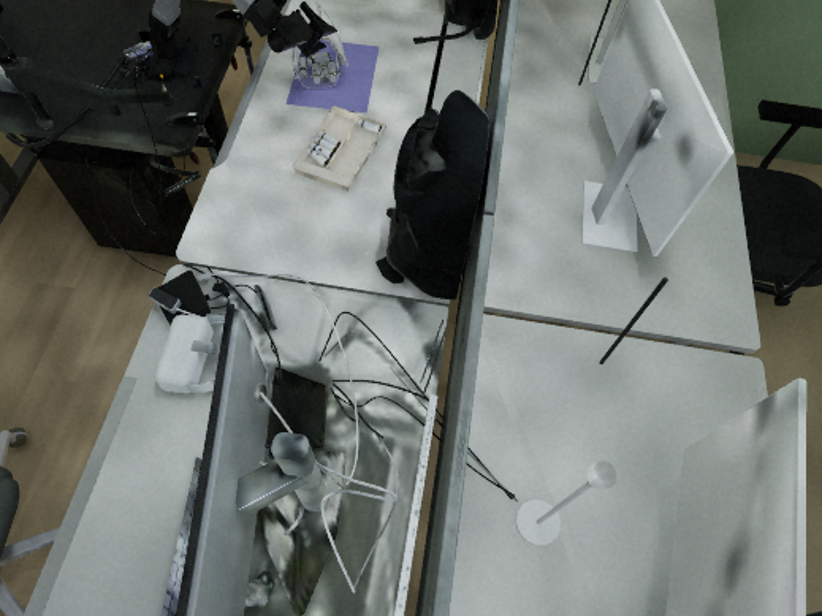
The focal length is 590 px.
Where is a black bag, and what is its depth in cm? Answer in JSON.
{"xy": [474, 13], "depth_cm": 200.8}
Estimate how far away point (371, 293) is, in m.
1.584
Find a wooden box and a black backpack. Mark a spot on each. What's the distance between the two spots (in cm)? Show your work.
Wooden box: at (342, 124), depth ≈ 184.6 cm
Black backpack: at (433, 181), depth ≈ 125.0 cm
Gap in the image plane ≈ 43.3 cm
Depth gap = 184.6 - 125.0 = 59.6 cm
Total distance = √(gap in the image plane² + depth gap²) = √(43.3² + 59.6²) = 73.7 cm
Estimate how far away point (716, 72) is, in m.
2.053
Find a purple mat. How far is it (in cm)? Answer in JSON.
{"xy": [358, 94], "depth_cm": 191.0}
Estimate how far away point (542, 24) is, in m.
2.124
